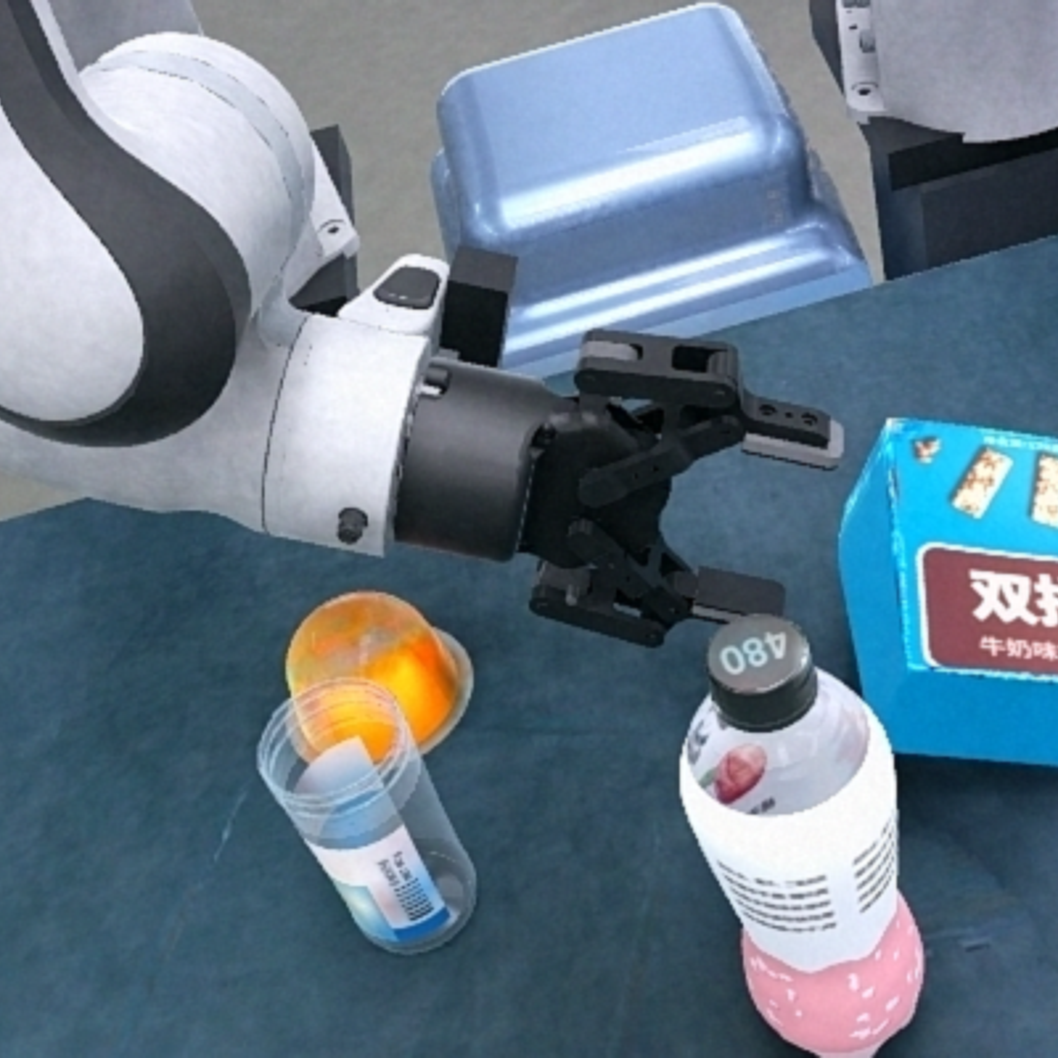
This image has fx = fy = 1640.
(1) Give me the width of the clear jar at (403, 829), please. Tell me briefly.
Solution: The physical width of the clear jar at (403, 829) comes out to 5.1 cm.
(2) Tell me how far into the scene the clear jar at (403, 829) sits, measured from the camera. Tell me briefly.
Solution: From where the picture was taken, the clear jar at (403, 829) is about 61.2 cm away.
